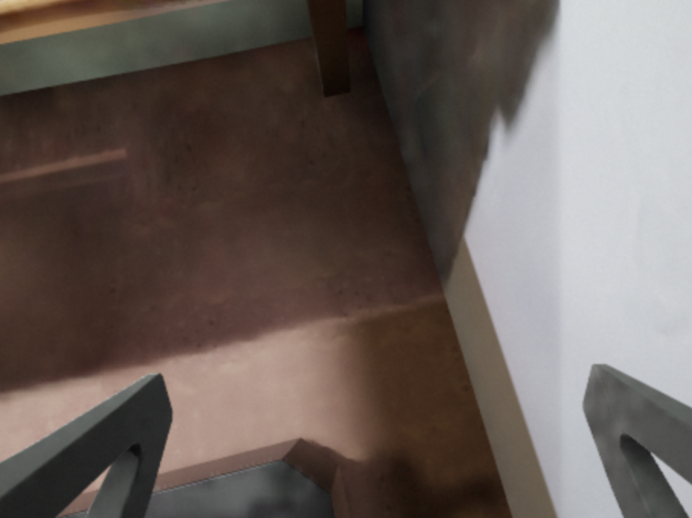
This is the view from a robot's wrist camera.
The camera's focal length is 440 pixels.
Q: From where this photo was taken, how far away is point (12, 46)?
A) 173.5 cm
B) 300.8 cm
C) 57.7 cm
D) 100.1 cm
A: D
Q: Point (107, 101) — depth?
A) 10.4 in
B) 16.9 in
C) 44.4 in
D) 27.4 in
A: C
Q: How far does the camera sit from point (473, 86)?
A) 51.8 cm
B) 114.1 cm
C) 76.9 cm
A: A
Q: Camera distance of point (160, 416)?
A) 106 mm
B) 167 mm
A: A
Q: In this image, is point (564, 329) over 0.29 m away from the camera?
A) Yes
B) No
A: A
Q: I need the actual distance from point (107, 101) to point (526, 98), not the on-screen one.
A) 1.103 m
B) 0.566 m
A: A
